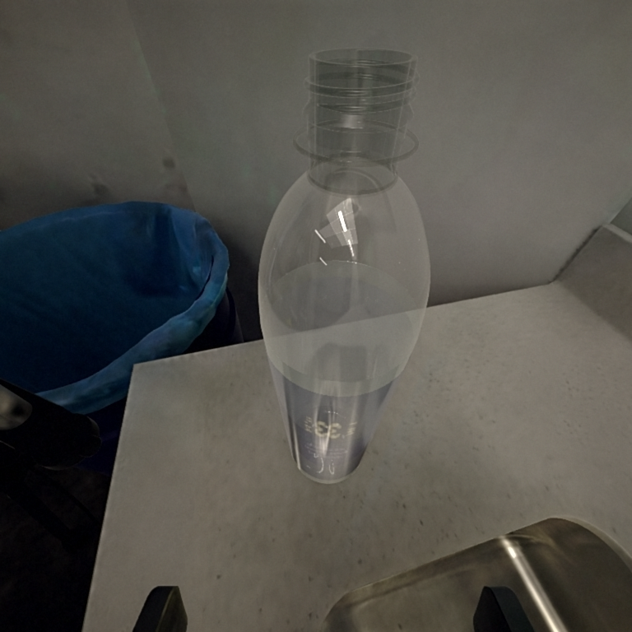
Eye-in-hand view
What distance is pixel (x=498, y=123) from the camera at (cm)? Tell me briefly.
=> Maybe 36.6 cm.
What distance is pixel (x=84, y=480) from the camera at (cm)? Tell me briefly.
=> Maybe 102.0 cm.
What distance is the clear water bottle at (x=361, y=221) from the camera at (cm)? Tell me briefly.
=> Maybe 7.5 cm.
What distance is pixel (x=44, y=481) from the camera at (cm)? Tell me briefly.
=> Maybe 101.6 cm.
